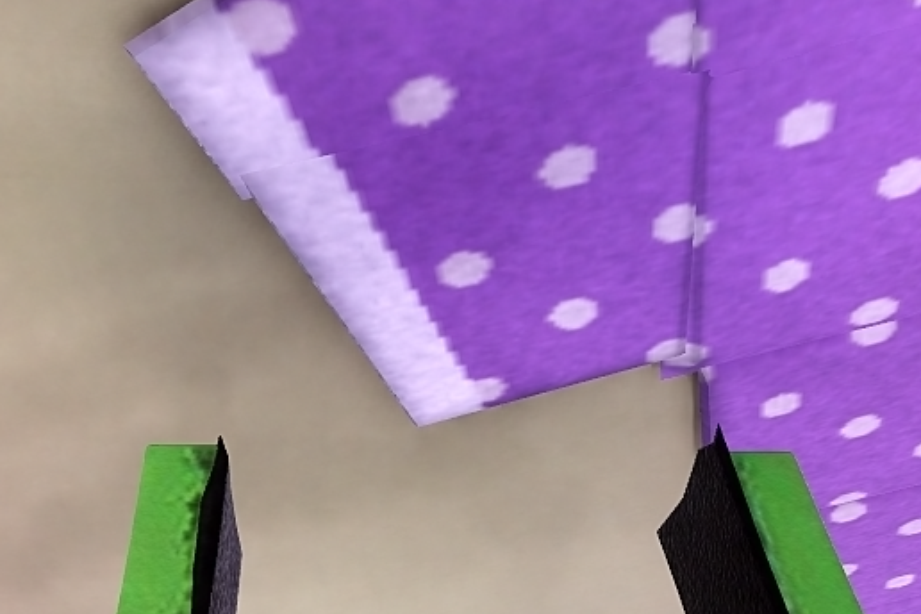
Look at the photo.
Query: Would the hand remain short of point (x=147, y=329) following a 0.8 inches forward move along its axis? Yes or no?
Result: Yes
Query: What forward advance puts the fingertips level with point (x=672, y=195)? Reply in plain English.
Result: 2 inches more.
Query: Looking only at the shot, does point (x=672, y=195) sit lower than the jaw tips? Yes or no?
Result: No.
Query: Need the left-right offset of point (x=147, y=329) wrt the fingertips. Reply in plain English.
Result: Looks like 2 inches to the left.
